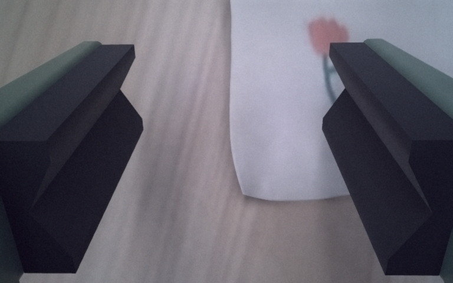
Operator: left/right distance from the fingertips to the point at (222, 219)
Robot: 0.1 inches left.
Operator: fingertips—the point at (248, 105) distance?
Options: 4.4 inches | 2.4 inches | 1.3 inches | 0.7 inches
Robot: 1.3 inches
Operator: hmm, the point at (410, 1)... left of my hand or right?
Options: left | right
Robot: right
